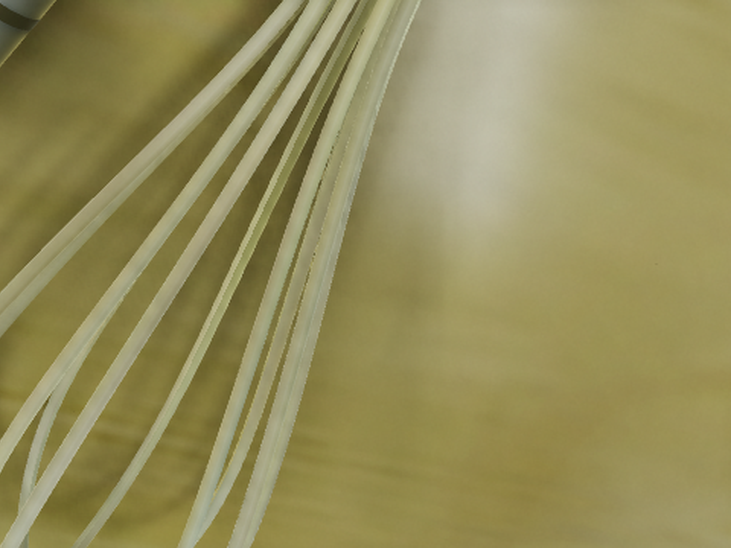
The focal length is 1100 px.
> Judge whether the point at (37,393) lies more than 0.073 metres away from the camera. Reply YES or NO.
YES
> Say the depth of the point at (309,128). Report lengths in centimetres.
17.5
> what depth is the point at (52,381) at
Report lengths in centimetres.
16.6
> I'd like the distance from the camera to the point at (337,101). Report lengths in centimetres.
15.6
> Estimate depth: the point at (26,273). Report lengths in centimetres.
16.5
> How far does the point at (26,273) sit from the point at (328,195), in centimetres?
4.8
